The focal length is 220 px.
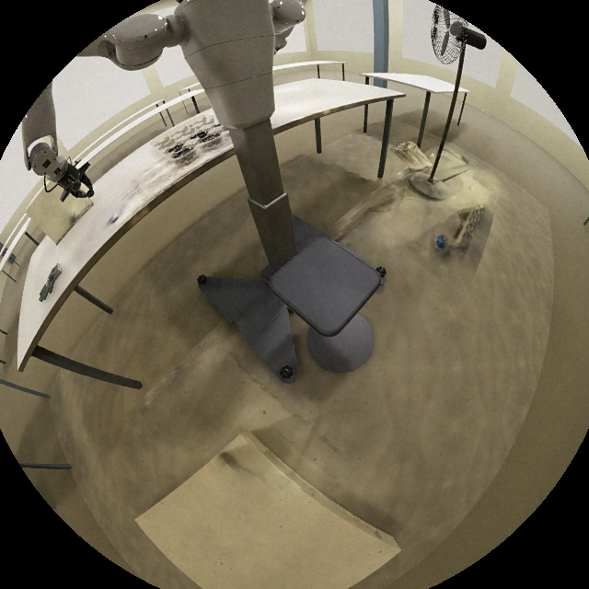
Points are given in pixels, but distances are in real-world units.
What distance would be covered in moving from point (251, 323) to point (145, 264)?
116.5 centimetres

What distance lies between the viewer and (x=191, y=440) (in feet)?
3.06

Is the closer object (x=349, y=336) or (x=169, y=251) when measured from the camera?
(x=349, y=336)

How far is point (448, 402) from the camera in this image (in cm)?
87.7

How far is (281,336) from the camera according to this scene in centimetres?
110.9

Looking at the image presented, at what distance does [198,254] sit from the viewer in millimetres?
1521

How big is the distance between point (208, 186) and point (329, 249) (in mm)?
1789

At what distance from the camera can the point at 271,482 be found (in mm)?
701

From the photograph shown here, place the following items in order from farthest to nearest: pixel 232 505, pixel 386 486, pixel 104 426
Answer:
pixel 104 426 > pixel 386 486 > pixel 232 505

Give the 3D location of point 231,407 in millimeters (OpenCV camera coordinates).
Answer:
(-323, 578, 1013)

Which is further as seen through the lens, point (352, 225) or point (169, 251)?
point (169, 251)

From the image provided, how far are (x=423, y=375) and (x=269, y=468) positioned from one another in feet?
2.86

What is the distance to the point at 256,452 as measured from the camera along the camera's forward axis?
0.77 metres

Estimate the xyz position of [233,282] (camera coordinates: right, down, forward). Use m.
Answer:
(-0.365, -0.069, 1.295)

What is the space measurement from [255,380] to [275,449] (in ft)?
1.22

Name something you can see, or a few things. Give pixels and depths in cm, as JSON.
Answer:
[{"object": "translucent plastic tray", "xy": [185, 130], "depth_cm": 82.1}]

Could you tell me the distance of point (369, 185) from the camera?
66.50 inches

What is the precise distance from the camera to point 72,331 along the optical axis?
1359mm
